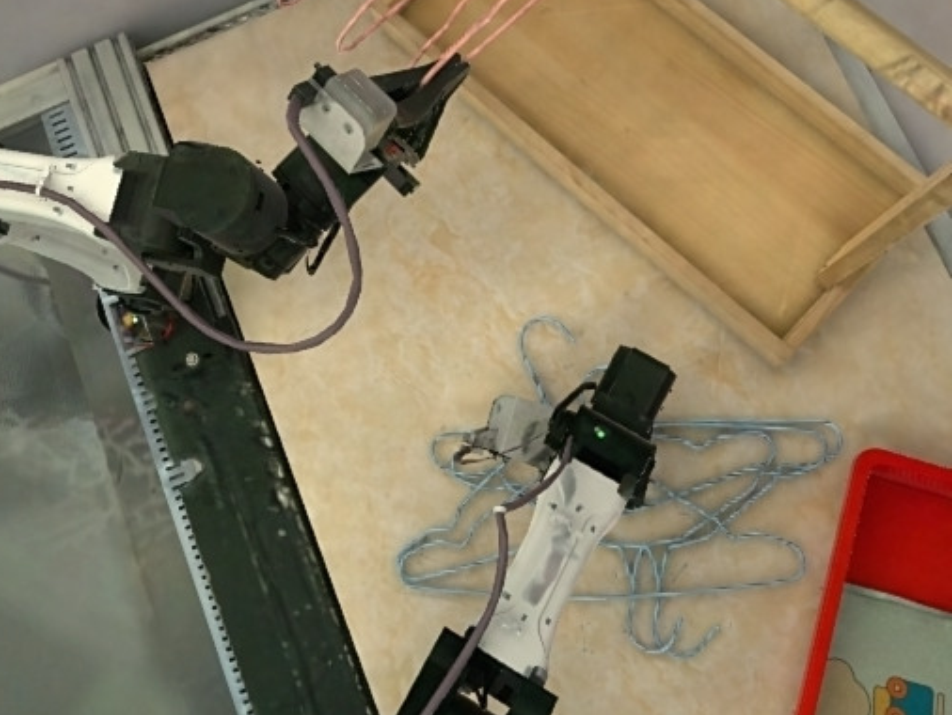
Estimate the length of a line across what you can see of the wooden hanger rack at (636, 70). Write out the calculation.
True size: about 24.5 cm
Edge pixels: (622, 236), (774, 59)
Size in the image = sqrt((774 - 622)^2 + (236 - 59)^2) = 233 px
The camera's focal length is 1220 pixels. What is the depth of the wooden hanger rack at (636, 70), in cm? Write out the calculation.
Depth = focal length * true size / size in the image = 1220 * 24.5 / 233 = 128.3 cm
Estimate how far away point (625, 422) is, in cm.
103.7
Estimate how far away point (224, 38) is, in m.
1.429
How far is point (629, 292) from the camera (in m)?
1.287
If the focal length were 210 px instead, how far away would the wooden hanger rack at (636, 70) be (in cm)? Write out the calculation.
Depth = focal length * true size / size in the image = 210 * 24.5 / 233 = 22.1 cm
